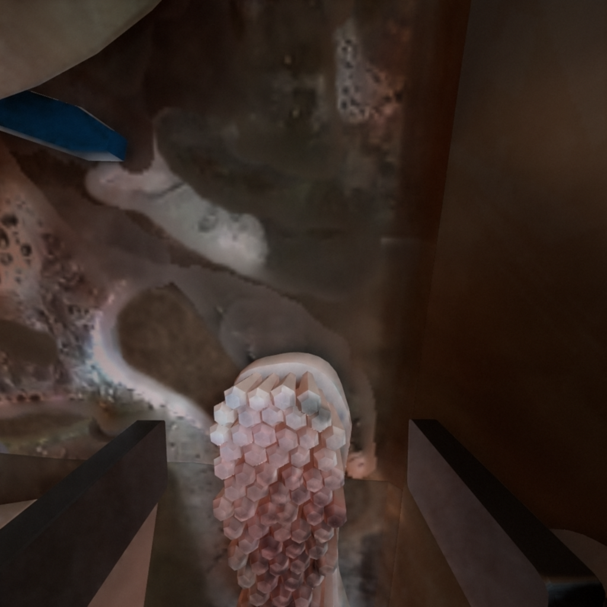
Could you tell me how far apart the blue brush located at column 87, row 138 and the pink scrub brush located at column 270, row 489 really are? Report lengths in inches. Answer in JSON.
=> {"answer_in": 5.5}
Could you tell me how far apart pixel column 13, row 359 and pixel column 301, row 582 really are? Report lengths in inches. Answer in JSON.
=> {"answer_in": 6.3}
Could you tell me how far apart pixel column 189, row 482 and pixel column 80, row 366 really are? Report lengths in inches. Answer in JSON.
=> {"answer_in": 3.2}
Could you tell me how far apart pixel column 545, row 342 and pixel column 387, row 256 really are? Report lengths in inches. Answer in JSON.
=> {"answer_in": 2.2}
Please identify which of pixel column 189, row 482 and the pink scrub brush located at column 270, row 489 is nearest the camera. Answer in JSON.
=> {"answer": "pink scrub brush located at column 270, row 489"}
